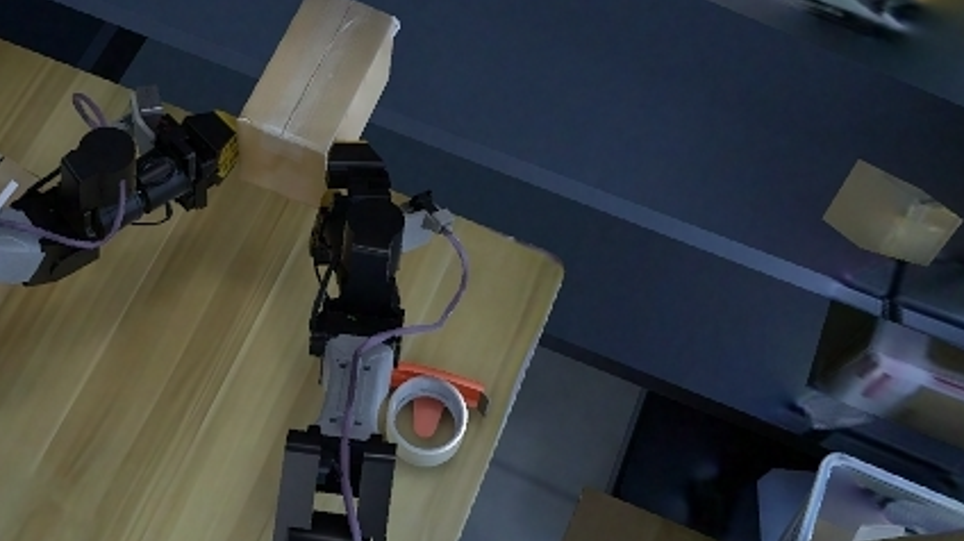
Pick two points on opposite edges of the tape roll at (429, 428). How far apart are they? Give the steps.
Actual size ≈ 10.3 cm
Endpoints: (421, 465), (444, 371)
Apparent size = √((444 − 421)² + (465 − 371)²) = 97 px
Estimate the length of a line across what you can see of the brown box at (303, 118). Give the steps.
Actual size ≈ 23.1 cm
Endpoints: (267, 190), (362, 2)
Apparent size = √((362 − 267)² + (190 − 2)²) = 211 px
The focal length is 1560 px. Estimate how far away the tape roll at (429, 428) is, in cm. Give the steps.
Distance from the camera = focal length × actual size / apparent size = 1560 × 10.3 / 97 = 165.6 cm
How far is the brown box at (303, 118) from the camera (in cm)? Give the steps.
Distance from the camera = focal length × actual size / apparent size = 1560 × 23.1 / 211 = 170.8 cm
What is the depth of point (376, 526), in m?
1.246
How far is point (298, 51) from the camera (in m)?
1.669
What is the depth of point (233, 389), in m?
1.730
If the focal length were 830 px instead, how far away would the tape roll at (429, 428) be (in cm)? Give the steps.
Distance from the camera = focal length × actual size / apparent size = 830 × 10.3 / 97 = 88.1 cm
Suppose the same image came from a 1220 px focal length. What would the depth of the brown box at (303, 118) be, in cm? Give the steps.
Distance from the camera = focal length × actual size / apparent size = 1220 × 23.1 / 211 = 133.6 cm
